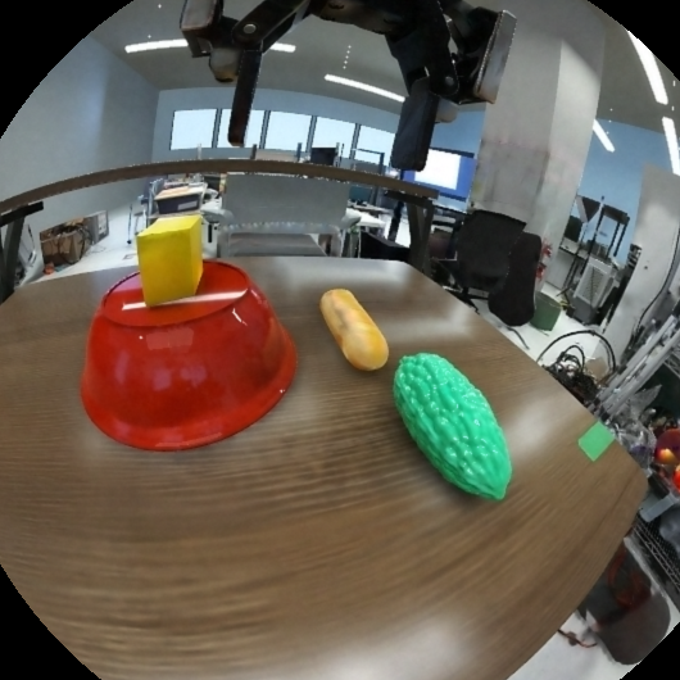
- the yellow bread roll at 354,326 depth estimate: 20.3 cm
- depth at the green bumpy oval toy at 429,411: 12.6 cm
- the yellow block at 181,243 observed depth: 12.4 cm
